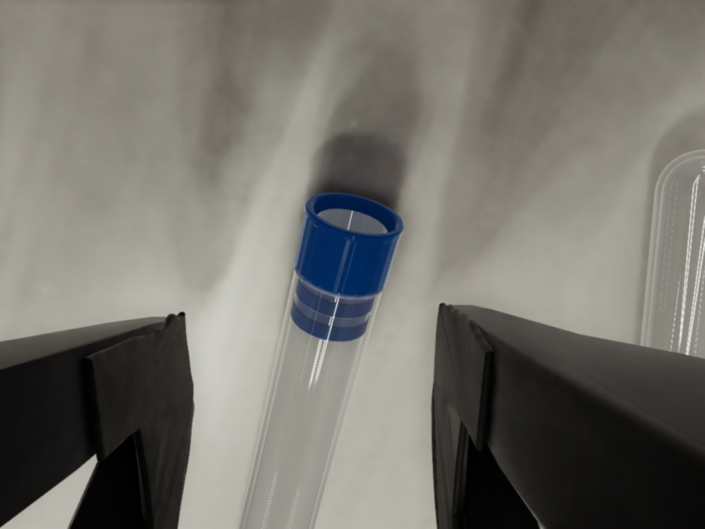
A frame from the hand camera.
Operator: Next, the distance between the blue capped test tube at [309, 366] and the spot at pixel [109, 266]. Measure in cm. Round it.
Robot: About 3 cm apart.
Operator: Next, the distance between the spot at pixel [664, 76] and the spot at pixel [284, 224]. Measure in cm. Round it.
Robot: About 5 cm apart.
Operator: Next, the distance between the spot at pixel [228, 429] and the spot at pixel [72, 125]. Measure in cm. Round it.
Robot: About 5 cm apart.
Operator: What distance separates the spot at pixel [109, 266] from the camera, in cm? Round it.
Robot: Roughly 10 cm.
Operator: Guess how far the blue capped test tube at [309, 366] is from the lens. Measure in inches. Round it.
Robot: 4 in or so.
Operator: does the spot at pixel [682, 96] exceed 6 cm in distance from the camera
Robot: Yep.
